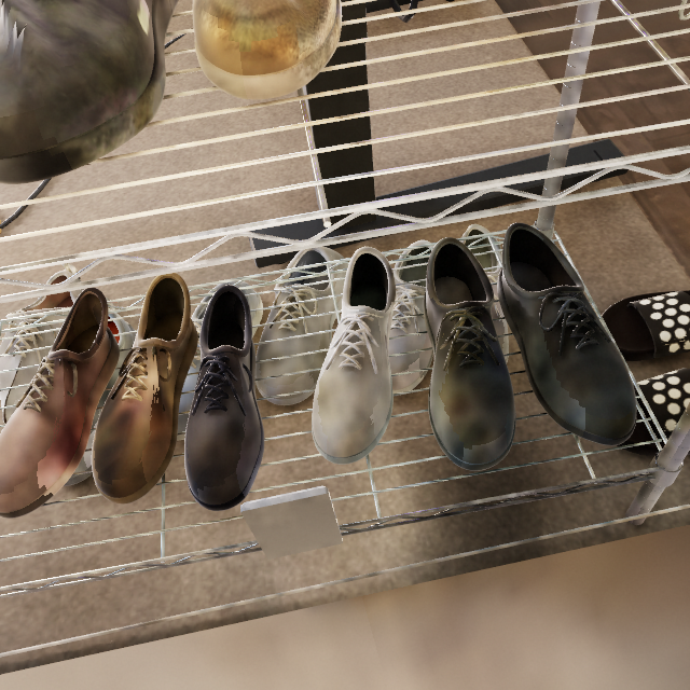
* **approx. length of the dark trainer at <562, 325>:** 277 millimeters.
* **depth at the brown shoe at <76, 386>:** 754 millimeters.
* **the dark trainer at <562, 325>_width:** 101 millimeters.
